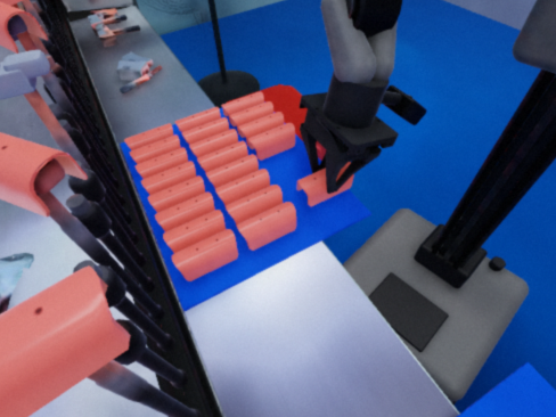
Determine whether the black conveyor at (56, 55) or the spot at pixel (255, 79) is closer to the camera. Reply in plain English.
Between the black conveyor at (56, 55) and the spot at pixel (255, 79), the one more in the foreground is the black conveyor at (56, 55).
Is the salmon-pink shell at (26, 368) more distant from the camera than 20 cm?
no
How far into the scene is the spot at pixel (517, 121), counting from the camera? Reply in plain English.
The spot at pixel (517, 121) is at a depth of 60.9 cm.
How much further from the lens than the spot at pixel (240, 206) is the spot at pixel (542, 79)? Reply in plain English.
The extra depth of the spot at pixel (542, 79) over the spot at pixel (240, 206) is 13.2 cm.
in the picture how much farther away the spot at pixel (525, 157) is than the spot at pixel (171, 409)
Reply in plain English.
Subtracting the depth of the spot at pixel (171, 409) from that of the spot at pixel (525, 157) gives 40.9 cm.
